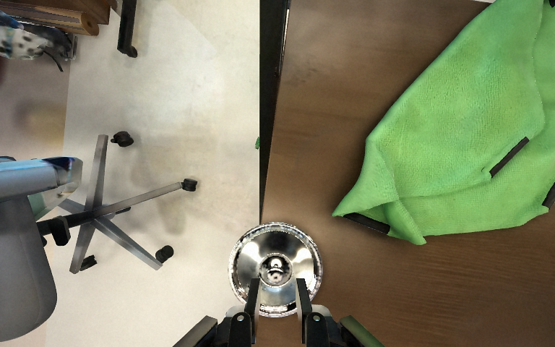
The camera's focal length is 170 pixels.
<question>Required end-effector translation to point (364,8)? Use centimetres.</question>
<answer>Right: 9 cm, up: 27 cm, forward: 4 cm.</answer>
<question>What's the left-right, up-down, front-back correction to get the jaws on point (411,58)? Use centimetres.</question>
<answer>Right: 14 cm, up: 22 cm, forward: 4 cm.</answer>
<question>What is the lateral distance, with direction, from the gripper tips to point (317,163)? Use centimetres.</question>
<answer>Right: 4 cm.</answer>
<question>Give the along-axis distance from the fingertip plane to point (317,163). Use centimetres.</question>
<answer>3 cm.</answer>
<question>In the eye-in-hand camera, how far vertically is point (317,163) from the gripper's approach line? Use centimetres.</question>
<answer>Up: 11 cm.</answer>
